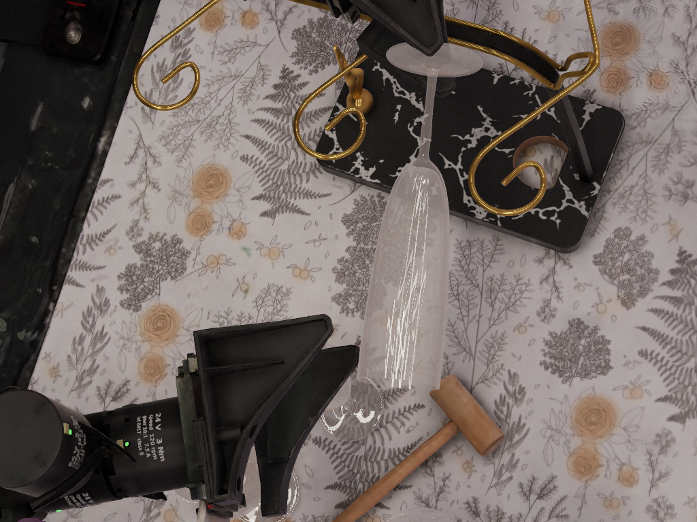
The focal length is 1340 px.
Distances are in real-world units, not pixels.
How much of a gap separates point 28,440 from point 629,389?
59.5 cm

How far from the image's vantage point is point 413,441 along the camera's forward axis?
1.199 m

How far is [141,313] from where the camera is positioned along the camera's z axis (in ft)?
4.205

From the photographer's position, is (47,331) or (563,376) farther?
(47,331)

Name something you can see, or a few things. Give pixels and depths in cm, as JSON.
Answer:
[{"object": "champagne flute", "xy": [393, 351], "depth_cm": 80.7}, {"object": "wine glass rack", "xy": [484, 168], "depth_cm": 123.6}, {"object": "wooden mallet", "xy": [474, 415], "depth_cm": 116.7}]

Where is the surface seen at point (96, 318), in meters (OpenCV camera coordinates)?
(-0.242, 0.055, 1.289)

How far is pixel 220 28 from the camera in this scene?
1.351 metres

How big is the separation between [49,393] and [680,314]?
59.0 centimetres

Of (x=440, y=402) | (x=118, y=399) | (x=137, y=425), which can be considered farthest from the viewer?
(x=118, y=399)

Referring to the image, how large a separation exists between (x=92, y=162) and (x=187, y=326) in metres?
0.208

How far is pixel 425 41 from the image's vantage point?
2.745ft

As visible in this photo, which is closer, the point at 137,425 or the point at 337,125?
the point at 137,425

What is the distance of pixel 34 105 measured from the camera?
1.368m

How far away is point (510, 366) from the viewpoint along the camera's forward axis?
1.201 metres

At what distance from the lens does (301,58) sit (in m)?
1.325

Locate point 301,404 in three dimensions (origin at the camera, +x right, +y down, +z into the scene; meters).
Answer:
(-0.031, 0.095, 0.886)

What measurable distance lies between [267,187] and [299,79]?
4.49 inches

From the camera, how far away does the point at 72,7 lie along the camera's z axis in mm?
1378
